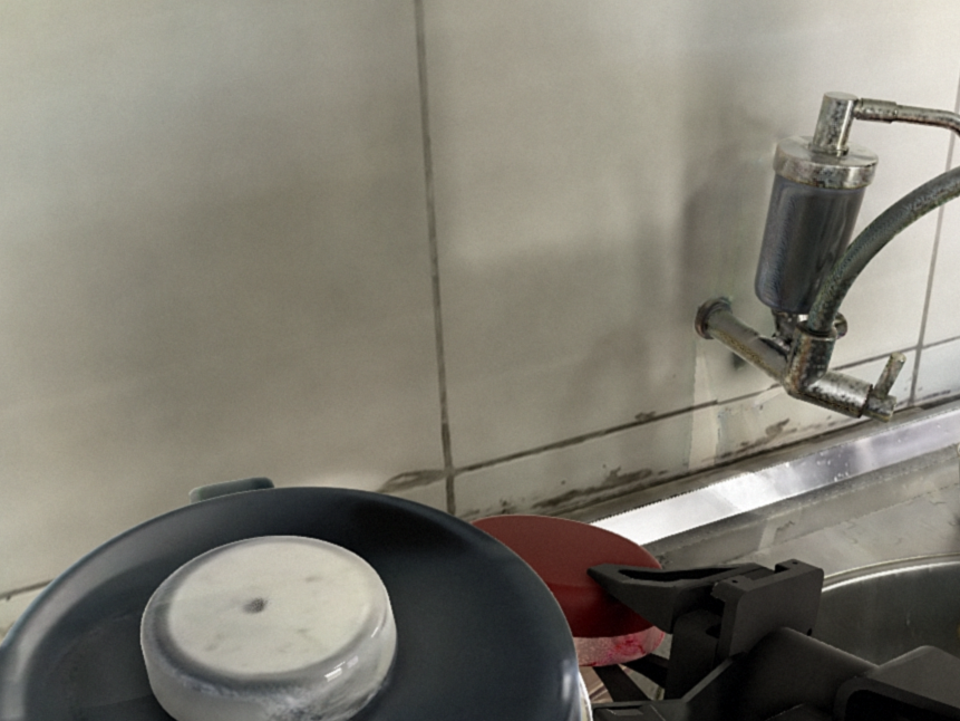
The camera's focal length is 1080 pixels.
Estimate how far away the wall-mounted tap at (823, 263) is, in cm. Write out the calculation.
True span ≈ 20.3 cm
Edge pixels: (773, 379), (894, 101)
Span in pixels = √((894 - 773)² + (379 - 101)²) = 303 px
Distance = focal length × true span / span in pixels = 1080 × 20.3 / 303 = 72.4 cm
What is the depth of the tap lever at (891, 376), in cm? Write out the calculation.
True span ≈ 5.1 cm
Edge pixels: (875, 419), (900, 353)
Span in pixels = √((900 - 875)² + (419 - 353)²) = 71 px
Distance = focal length × true span / span in pixels = 1080 × 5.1 / 71 = 77.6 cm
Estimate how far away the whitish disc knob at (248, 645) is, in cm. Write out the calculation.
True span ≈ 5.2 cm
Edge pixels: (147, 671), (391, 609)
Span in pixels = √((391 - 147)² + (671 - 609)²) = 252 px
Distance = focal length × true span / span in pixels = 1080 × 5.2 / 252 = 22.3 cm
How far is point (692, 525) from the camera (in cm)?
89.9
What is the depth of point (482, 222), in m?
0.751
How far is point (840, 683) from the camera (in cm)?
42.5
